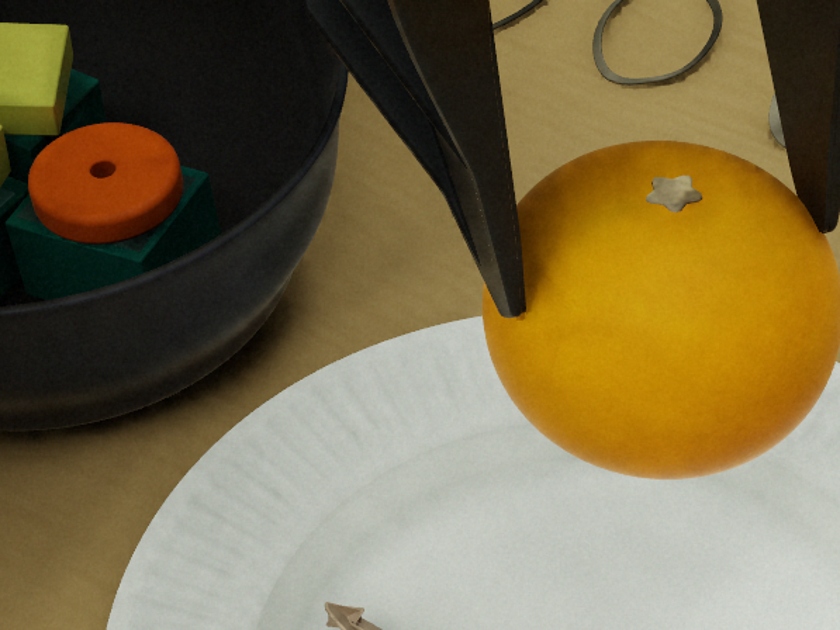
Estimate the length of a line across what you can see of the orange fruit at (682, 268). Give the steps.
Real size ≈ 7.2 cm
Edges: (600, 468), (730, 153)
Size in pixels = √((730 − 600)² + (468 − 153)²) = 341 px
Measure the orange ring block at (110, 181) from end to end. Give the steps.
Real size ≈ 3.8 cm
Edges: (30, 200), (179, 166)
Size in pixels = √((179 − 30)² + (200 − 166)²) = 153 px
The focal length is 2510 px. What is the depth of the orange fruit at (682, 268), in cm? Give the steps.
Depth = focal length × real size / size in pixels = 2510 × 7.2 / 341 = 53.0 cm
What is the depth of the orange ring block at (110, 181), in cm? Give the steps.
Depth = focal length × real size / size in pixels = 2510 × 3.8 / 153 = 62.3 cm
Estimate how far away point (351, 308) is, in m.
0.686
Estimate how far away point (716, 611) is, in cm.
62.4
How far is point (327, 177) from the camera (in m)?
0.645
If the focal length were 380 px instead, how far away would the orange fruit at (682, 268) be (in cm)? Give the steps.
Depth = focal length × real size / size in pixels = 380 × 7.2 / 341 = 8.0 cm
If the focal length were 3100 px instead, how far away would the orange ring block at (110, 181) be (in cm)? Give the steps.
Depth = focal length × real size / size in pixels = 3100 × 3.8 / 153 = 77.0 cm
